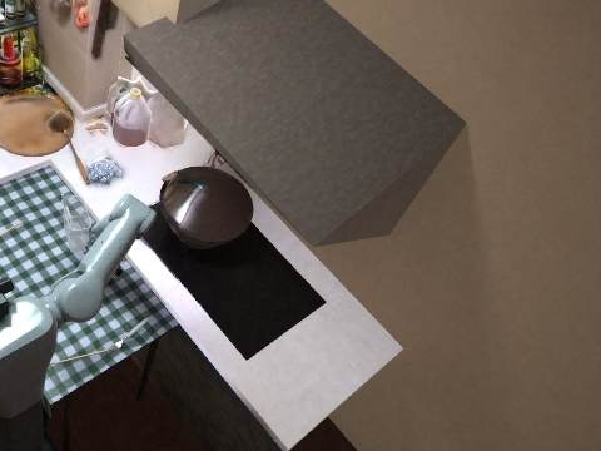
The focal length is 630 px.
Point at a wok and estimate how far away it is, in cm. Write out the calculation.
Position in the image: (226, 206)
Edge pixels: (160, 206), (252, 206)
Apparent size = 252 - 160 = 92 px
Physical size ~ 35.5 cm
Depth = focal length * physical size / apparent size = 630 * 35.5 / 92 = 243.1 cm
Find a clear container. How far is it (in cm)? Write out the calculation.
Position in the image: (71, 231)
Edge pixels: (74, 195), (80, 252)
Apparent size = sqrt((80 - 74)**2 + (252 - 195)**2) = 57 px
Physical size ~ 21.4 cm
Depth = focal length * physical size / apparent size = 630 * 21.4 / 57 = 236.5 cm
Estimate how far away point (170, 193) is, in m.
2.355
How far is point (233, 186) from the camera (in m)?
2.453
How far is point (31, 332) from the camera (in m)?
1.566
